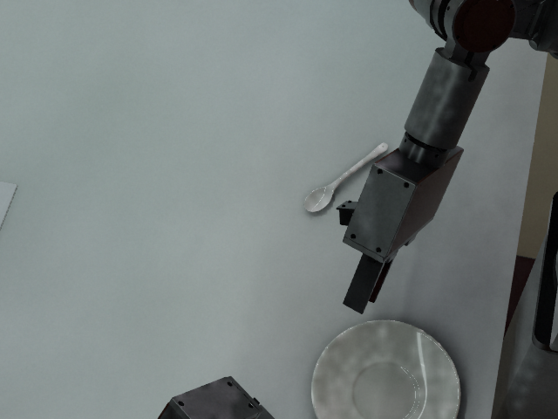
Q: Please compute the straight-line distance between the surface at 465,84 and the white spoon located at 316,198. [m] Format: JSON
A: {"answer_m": 0.291}
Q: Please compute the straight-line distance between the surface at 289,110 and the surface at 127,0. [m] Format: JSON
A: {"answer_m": 0.267}
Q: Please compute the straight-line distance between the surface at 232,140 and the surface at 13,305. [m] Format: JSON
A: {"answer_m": 0.310}
